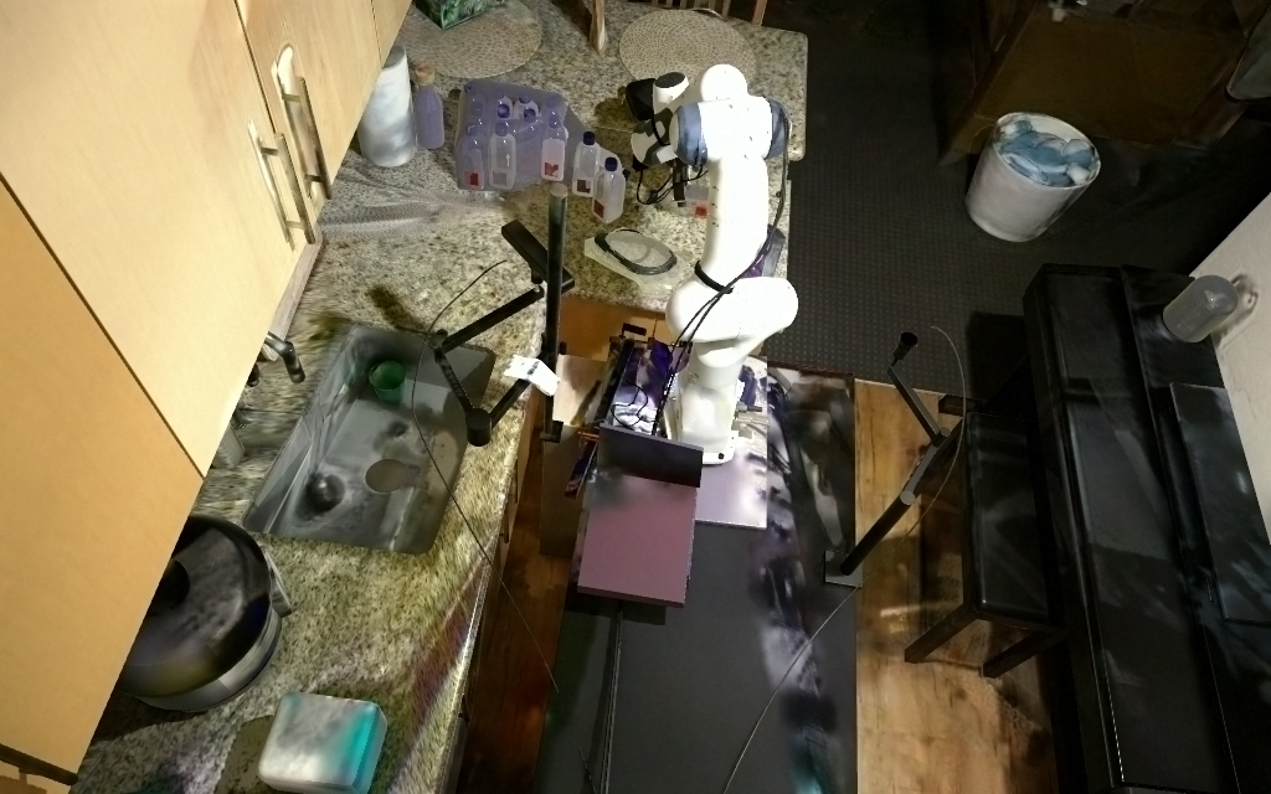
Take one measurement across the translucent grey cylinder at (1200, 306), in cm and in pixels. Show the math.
True size ≈ 11.7 cm
Edges: (1184, 290), (1218, 324)
Size in the image = √((1218 - 1184)² + (324 - 290)²) = 48 px
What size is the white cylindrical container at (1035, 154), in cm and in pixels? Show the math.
True size ≈ 51.0 cm
Edges: (1001, 239), (1061, 119)
Size in the image = √((1061 - 1001)² + (239 - 119)²) = 134 px
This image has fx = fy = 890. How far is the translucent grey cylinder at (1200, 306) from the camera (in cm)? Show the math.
Distance from the camera = focal length · true size / size in the image = 890 · 11.7 / 48 = 216.9 cm
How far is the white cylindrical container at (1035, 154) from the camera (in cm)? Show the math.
Distance from the camera = focal length · true size / size in the image = 890 · 51.0 / 134 = 338.7 cm
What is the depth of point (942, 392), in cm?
312.6
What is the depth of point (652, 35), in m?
2.445
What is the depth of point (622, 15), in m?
2.485
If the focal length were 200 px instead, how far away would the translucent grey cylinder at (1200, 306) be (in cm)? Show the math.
Distance from the camera = focal length · true size / size in the image = 200 · 11.7 / 48 = 48.8 cm
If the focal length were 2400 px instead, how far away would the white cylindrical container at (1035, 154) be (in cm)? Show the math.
Distance from the camera = focal length · true size / size in the image = 2400 · 51.0 / 134 = 913.4 cm
